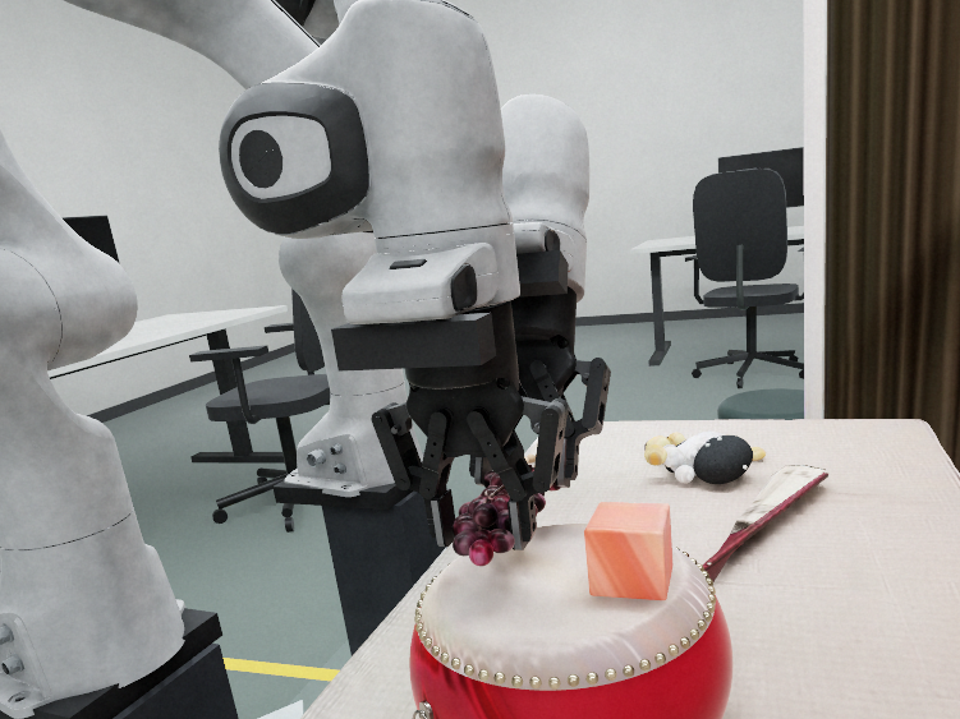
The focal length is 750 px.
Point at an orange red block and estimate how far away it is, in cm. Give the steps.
Position in the image: (618, 530)
Endpoints: (628, 503), (628, 597)
Apparent size = 597 - 503 = 94 px
True size: about 6.6 cm
Depth = focal length * true size / apparent size = 750 * 6.6 / 94 = 52.7 cm
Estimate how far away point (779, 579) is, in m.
0.760
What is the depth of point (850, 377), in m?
1.434
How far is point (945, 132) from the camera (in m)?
1.178
